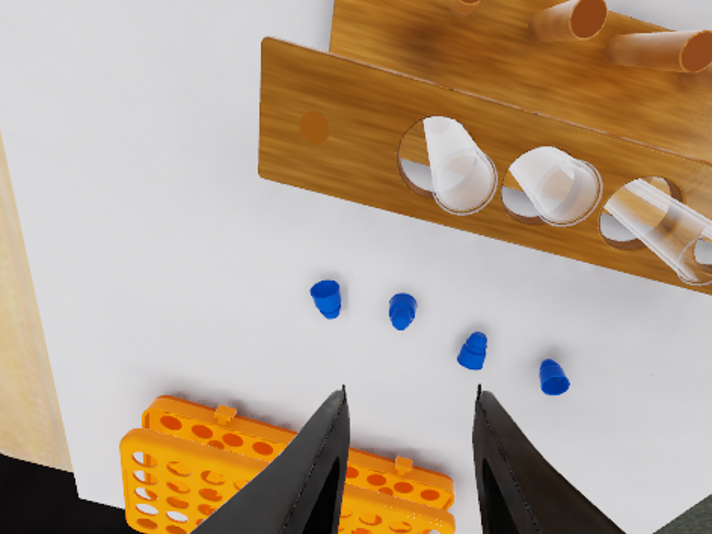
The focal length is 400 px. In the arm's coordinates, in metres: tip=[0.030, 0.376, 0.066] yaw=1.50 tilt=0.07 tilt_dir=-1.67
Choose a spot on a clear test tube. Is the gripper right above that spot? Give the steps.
Clear test tube: at (634, 205)
Where the gripper would land: (423, 250)
Error right in the picture ≈ 0.060 m
Error up in the picture ≈ 0.053 m
Picture right, in the arm's axes = (cos(yaw), sin(yaw)) = (cos(1.50), sin(1.50)) = (0.071, 0.997)
Picture up, in the arm's axes = (-sin(yaw), cos(yaw)) = (-0.997, 0.071)
Move = error right × picture right + error up × picture up = 0.060 × (0.071, 0.997) + 0.053 × (-0.997, 0.071) = (-0.049, 0.064) m
Goal = tip + move = (0.030, 0.376) + (-0.049, 0.064) = (-0.019, 0.440) m
Distance to move = √((-0.049)² + 0.064²) = 0.081 m
Lined up (within 0.02 m)? 0.081 ≥ 0.02, so no
